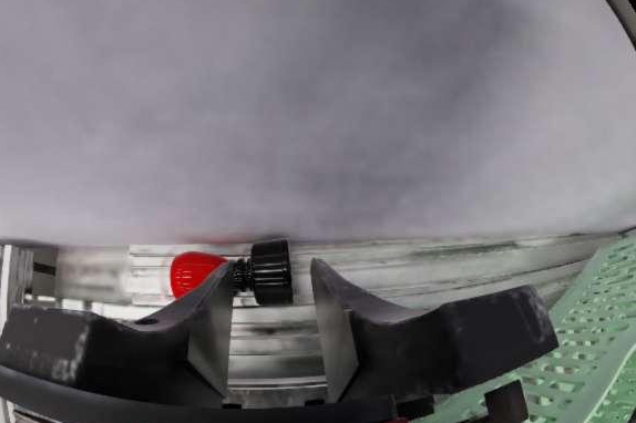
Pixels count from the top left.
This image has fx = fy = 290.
the spot at pixel [500, 246] lateral side vs the fingertips: right
fingertips to the spot at pixel [6, 224] (centimeters): 16.9
the spot at pixel [146, 259] along-axis offset from the gripper tips (centimeters): 4.0
